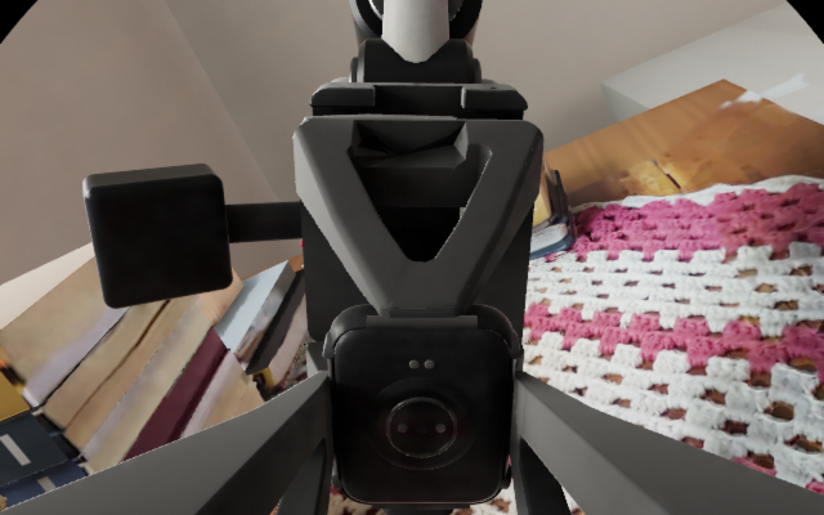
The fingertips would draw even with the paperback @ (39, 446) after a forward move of 94 mm.
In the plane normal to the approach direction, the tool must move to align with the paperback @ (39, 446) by 149 mm left and 86 mm down.
